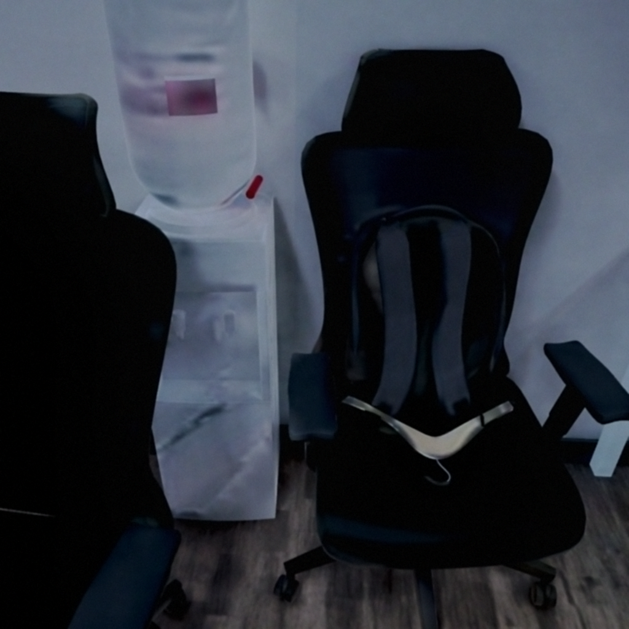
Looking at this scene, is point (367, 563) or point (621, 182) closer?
point (367, 563)

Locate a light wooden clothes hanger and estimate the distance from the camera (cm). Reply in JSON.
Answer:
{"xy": [413, 437], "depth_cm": 118.0}

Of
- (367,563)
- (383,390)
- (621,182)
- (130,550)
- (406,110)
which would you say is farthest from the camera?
(621,182)

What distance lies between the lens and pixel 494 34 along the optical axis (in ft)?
3.798

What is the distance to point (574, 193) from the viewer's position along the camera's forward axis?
1.319 m

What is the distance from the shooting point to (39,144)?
2.634 ft

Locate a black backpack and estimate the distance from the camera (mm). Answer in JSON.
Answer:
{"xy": [443, 343], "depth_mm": 1193}

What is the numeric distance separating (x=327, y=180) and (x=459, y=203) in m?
0.291

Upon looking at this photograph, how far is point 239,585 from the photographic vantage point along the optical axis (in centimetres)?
139.5

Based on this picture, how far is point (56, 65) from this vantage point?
48.53 inches

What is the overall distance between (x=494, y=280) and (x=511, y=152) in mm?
270

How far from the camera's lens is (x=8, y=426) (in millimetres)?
963

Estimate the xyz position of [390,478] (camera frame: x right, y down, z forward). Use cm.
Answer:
(14.7, 31.8, 110.7)

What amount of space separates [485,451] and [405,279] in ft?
1.279

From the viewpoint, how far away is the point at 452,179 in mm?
1210

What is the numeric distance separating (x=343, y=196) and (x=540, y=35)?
511mm

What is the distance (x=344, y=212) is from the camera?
1.212 m

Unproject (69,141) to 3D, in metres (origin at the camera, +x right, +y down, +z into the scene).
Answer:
(-0.341, -0.240, 0.792)

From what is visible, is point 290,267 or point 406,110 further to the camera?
point 290,267
